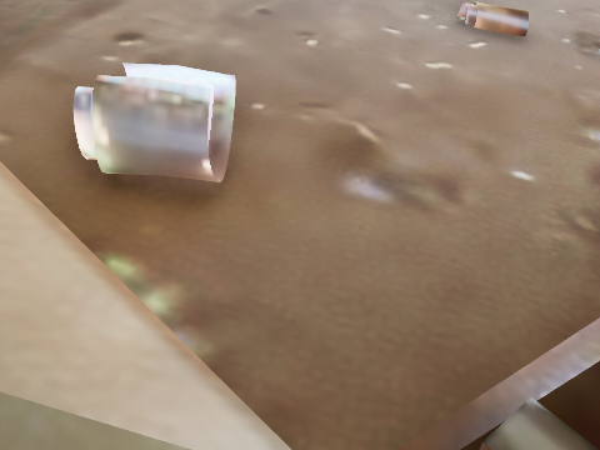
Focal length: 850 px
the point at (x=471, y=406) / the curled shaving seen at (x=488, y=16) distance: 234 millimeters
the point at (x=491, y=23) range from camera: 317 millimeters
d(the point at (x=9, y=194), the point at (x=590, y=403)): 79 millimeters
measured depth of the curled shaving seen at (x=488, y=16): 316 millimeters
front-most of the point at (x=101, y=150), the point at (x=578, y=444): The point at (x=578, y=444)
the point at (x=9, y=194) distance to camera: 101 millimeters
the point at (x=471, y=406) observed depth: 109 millimeters
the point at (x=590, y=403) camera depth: 113 millimeters
